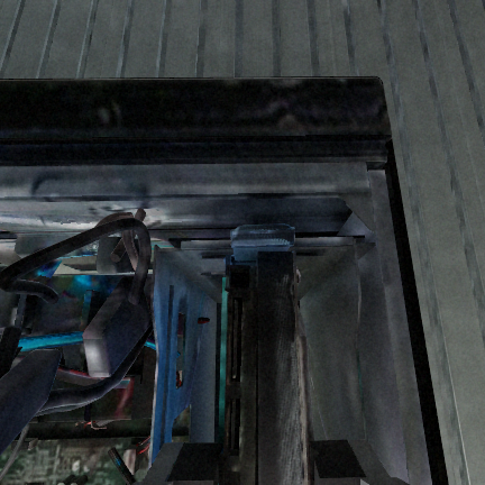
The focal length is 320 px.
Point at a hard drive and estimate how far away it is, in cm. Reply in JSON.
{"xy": [265, 433], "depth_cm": 7.5}
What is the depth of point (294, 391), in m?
0.078
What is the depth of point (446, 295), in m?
0.260
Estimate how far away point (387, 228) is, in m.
0.090
